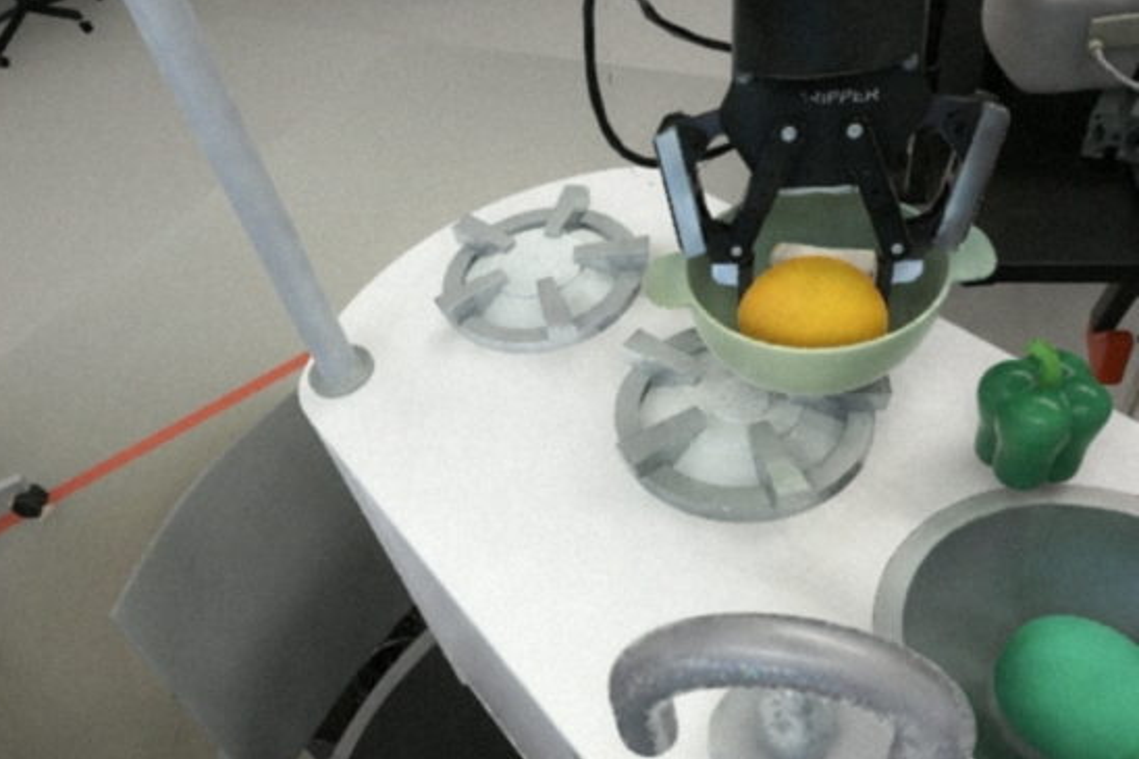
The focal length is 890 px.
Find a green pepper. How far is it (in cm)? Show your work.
Location: (1029, 396)
Opposite edges: (996, 478), (1072, 353)
Size in pixels = √((1072 - 996)² + (478 - 353)²) = 146 px
Actual size ≈ 6.3 cm
Depth = focal length · actual size / size in pixels = 890 · 6.3 / 146 = 38.4 cm
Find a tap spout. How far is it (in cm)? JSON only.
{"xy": [647, 674], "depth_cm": 24.6}
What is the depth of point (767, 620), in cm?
23.0
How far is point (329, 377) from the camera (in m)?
0.559
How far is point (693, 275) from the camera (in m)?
0.453
